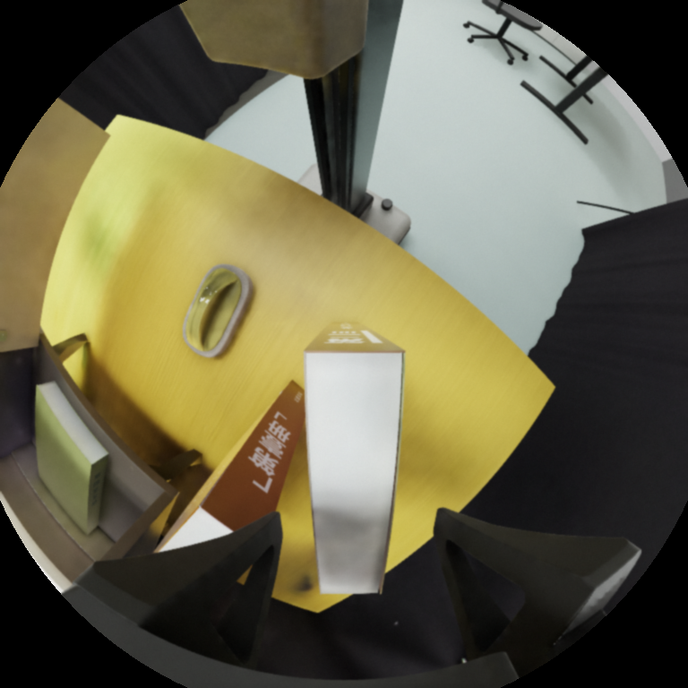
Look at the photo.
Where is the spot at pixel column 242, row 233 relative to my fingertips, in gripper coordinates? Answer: 157 mm left; 234 mm up; 258 mm forward
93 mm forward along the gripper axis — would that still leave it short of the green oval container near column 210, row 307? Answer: yes
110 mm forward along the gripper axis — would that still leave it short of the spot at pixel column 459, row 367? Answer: yes
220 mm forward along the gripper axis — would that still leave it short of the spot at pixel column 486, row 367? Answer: yes
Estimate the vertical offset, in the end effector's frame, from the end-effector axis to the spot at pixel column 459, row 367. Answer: 34 mm up
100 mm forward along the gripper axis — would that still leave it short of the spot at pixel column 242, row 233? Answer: yes
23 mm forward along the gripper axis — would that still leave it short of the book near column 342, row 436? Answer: no
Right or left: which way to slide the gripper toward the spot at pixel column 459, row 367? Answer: right
